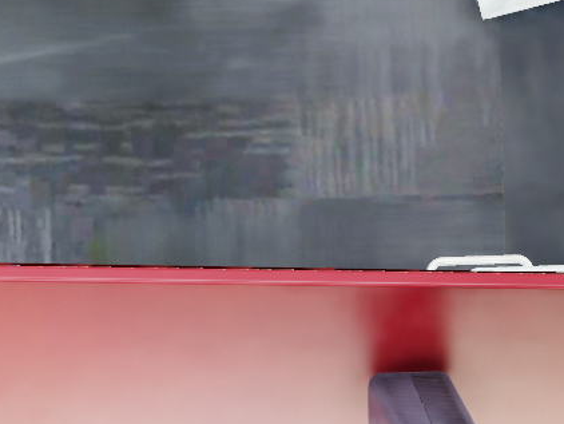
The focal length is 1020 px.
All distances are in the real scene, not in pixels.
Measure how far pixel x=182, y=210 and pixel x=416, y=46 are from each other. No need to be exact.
1 ft
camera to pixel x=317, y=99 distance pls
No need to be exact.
4 ft
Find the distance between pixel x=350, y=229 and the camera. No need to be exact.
4 ft
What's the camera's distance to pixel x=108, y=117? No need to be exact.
4 ft
